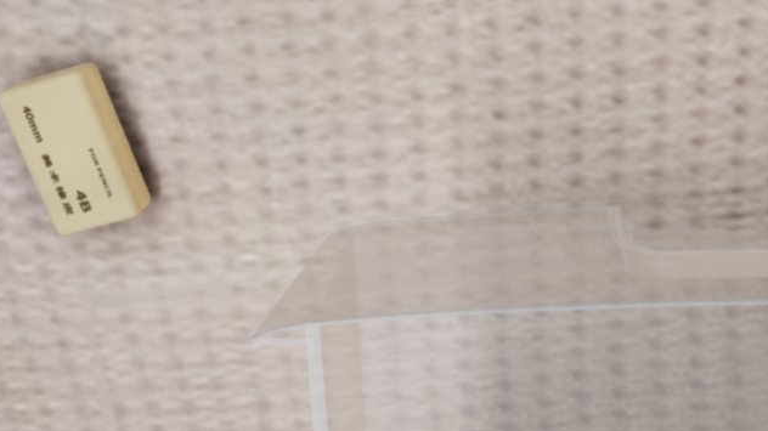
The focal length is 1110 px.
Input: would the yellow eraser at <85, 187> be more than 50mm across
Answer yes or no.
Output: no
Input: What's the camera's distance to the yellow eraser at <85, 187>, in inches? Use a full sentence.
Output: The depth of the yellow eraser at <85, 187> is 12.0in.
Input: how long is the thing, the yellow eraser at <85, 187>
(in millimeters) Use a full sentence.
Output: At full length, the yellow eraser at <85, 187> measures close to 43mm.
